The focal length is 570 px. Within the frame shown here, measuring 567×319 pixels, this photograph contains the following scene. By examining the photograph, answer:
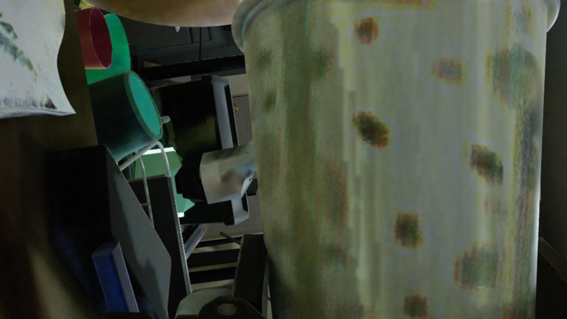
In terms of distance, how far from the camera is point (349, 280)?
124mm

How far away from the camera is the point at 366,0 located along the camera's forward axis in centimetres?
12.5

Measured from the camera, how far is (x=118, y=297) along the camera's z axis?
12.80 inches

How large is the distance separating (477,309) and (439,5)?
0.066 metres

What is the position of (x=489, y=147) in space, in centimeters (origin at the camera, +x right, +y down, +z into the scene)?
(4.5, -0.3, 12.5)

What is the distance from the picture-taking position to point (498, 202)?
0.410 ft

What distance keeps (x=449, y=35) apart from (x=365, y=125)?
27 mm

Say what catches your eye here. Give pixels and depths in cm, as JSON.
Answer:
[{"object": "dark rectangular block", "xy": [113, 242], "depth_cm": 33.4}]

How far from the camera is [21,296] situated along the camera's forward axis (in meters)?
0.299

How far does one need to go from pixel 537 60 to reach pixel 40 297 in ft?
0.937

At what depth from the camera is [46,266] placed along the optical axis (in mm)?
330

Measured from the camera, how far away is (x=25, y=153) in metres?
0.323

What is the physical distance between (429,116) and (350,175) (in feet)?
0.069

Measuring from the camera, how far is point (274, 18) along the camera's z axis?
0.457 feet

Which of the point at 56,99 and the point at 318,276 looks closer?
the point at 318,276

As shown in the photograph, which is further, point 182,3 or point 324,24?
point 182,3

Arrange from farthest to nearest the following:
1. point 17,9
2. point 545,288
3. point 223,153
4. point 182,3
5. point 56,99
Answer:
point 223,153, point 56,99, point 17,9, point 182,3, point 545,288

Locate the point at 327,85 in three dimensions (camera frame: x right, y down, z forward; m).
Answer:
(0.010, -0.017, 0.128)
